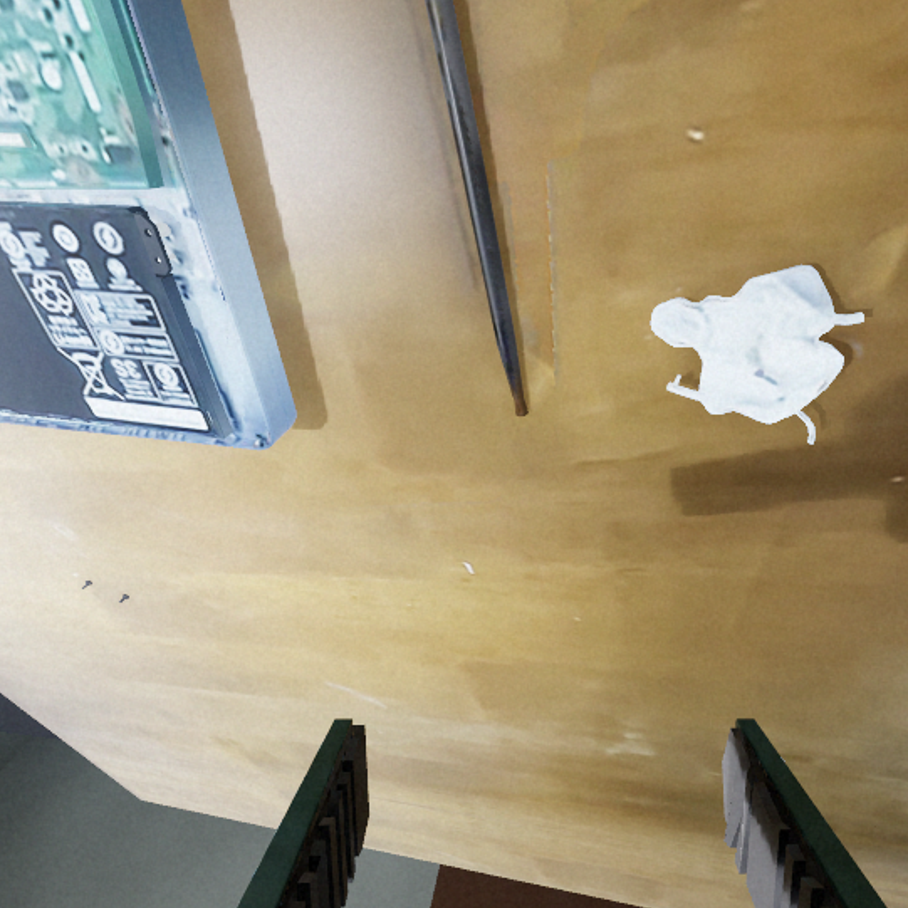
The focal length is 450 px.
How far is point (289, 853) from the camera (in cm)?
7.5
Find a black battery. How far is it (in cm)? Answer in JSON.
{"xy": [51, 313], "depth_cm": 16.7}
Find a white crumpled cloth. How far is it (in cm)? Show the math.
Location: (777, 370)
Endpoints: (668, 301), (838, 372)
Span in the image = √((838 − 668)² + (372 − 301)²) = 184 px
Real span ≈ 5.7 cm
Distance = focal length × real span ÷ span in the image = 450 × 5.7 ÷ 184 = 13.9 cm
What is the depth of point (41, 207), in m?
0.145
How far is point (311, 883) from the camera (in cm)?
7.2
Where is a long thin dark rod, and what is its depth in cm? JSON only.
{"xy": [467, 145], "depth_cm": 12.8}
